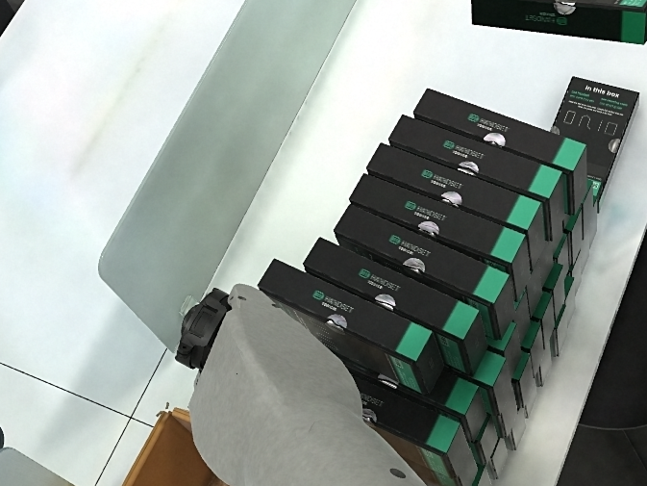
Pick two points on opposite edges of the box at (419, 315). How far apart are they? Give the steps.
True span ≈ 22.1 cm
Edge pixels: (305, 258), (486, 348)
Span in pixels = √((486 - 305)² + (348 - 258)²) = 202 px
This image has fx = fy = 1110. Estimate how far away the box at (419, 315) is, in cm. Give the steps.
Depth = focal length × true span / span in pixels = 1110 × 22.1 / 202 = 121.4 cm
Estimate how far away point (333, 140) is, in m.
1.796
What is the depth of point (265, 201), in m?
1.764
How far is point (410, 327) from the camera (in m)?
1.154
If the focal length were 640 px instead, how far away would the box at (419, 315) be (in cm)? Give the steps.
Depth = focal length × true span / span in pixels = 640 × 22.1 / 202 = 70.0 cm
